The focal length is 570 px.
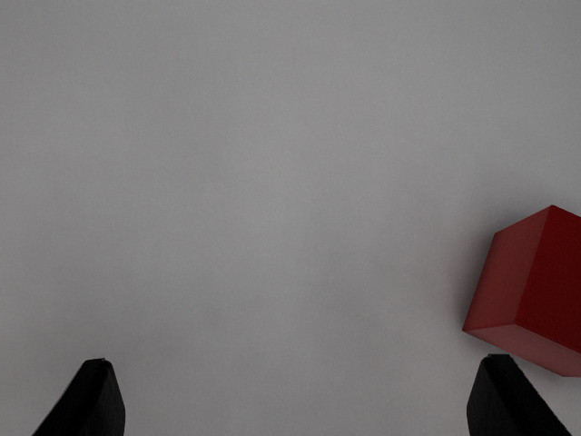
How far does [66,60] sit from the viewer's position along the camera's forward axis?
252 mm

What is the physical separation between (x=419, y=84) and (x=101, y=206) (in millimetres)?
155

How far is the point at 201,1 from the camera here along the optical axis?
266mm

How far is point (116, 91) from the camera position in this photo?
0.25 meters

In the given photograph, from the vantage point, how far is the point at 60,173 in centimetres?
23.9

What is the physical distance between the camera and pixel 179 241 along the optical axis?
0.24 metres

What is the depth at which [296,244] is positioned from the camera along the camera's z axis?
0.24 m

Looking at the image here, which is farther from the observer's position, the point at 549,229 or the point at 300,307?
the point at 300,307

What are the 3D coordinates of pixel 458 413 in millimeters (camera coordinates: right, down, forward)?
(69, 80, 233)

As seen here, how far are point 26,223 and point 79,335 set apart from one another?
5.1cm

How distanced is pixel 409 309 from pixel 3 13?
0.22 metres

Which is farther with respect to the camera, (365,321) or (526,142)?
(526,142)

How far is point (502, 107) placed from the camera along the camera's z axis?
0.884 ft

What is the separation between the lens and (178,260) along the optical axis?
0.772ft

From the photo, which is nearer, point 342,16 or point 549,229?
point 549,229

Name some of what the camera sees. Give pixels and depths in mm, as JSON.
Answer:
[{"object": "red cube", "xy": [558, 316], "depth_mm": 198}]

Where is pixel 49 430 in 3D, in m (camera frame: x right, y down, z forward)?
(-0.044, 0.039, 0.103)

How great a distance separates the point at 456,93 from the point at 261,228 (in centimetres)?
11.3
